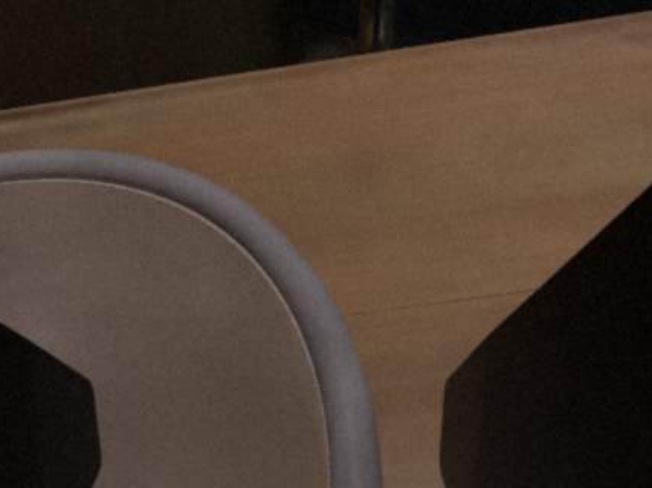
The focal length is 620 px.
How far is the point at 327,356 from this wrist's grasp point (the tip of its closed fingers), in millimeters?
15

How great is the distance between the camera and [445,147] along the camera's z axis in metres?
0.257

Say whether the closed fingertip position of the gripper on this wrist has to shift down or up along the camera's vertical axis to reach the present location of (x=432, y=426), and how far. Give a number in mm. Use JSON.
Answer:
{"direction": "down", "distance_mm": 34}

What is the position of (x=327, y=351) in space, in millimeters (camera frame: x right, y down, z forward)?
(0, 11, 62)

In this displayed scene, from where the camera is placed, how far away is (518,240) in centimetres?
22.3

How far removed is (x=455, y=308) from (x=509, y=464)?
16.2 cm

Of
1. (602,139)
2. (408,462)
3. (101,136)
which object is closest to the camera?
(408,462)

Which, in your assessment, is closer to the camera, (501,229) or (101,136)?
(501,229)

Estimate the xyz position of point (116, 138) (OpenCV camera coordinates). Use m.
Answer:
(-0.097, -0.049, 0.283)

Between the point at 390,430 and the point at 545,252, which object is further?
the point at 545,252

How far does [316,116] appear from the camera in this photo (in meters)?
0.277

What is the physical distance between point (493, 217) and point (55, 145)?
19.9 cm

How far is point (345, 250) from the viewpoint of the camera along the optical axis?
0.228 m

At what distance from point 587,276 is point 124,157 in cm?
6.5

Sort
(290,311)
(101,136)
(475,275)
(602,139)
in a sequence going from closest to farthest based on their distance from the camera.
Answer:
(290,311) < (475,275) < (602,139) < (101,136)

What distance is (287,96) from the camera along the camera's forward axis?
288 mm

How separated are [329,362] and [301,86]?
24.7cm

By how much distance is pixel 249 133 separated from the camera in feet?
0.902

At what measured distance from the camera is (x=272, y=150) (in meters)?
0.266

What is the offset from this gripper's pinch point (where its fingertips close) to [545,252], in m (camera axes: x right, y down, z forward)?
(0.084, -0.018, 0.147)

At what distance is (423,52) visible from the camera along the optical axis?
29.9 centimetres

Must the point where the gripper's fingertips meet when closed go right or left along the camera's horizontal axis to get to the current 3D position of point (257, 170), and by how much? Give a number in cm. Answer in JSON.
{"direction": "left", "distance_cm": 2.2}

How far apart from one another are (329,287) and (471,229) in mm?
57

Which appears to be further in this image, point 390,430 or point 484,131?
point 484,131

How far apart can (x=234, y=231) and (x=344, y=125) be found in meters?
0.204

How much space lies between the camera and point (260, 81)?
11.73 inches

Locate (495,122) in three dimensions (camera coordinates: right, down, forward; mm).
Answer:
(72, -51, 263)
